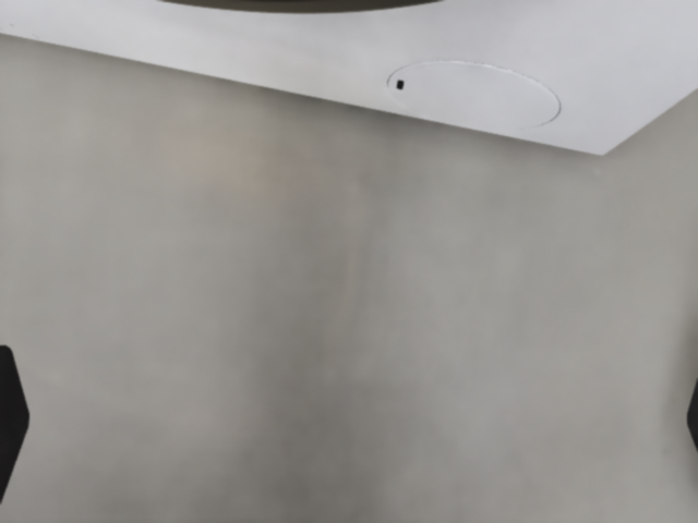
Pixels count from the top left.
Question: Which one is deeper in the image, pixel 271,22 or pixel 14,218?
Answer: pixel 14,218

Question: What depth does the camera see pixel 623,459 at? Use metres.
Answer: 0.477

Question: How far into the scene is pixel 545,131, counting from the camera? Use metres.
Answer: 0.448

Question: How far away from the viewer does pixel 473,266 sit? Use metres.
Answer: 0.497

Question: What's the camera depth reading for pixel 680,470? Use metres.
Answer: 0.476

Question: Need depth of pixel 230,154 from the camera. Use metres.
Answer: 0.510

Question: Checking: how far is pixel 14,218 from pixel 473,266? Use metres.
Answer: 0.353

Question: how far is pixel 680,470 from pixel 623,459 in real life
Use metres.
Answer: 0.042

